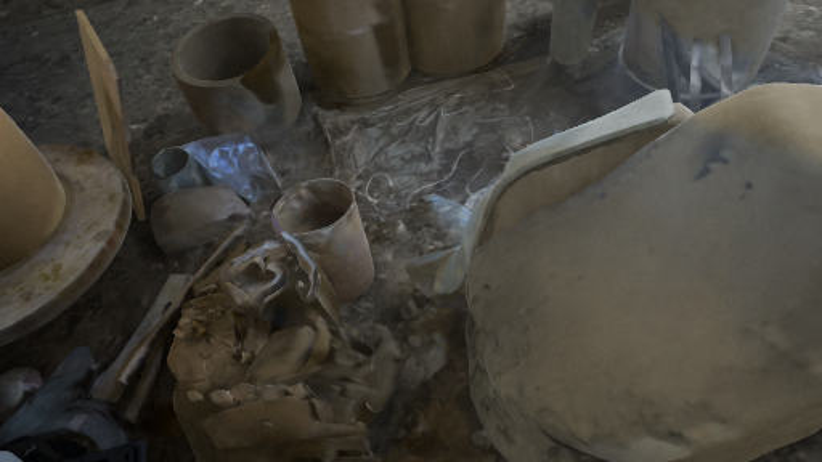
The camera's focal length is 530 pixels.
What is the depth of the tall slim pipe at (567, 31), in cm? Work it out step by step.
Actual size ≈ 9.6 cm
Edges: (550, 30), (592, 33)
Size in the image = sqrt((592 - 550)^2 + (33 - 30)^2) = 42 px
Distance from the camera = focal length * actual size / size in the image = 530 * 9.6 / 42 = 121.1 cm
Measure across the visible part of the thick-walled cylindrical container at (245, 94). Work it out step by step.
Actual size ≈ 33.0 cm
Edges: (208, 20), (270, 144)
Size in the image = sqrt((270 - 208)^2 + (144 - 20)^2) = 139 px
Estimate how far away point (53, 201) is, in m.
0.969
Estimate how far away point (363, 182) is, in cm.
122.3
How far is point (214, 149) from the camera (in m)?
1.177
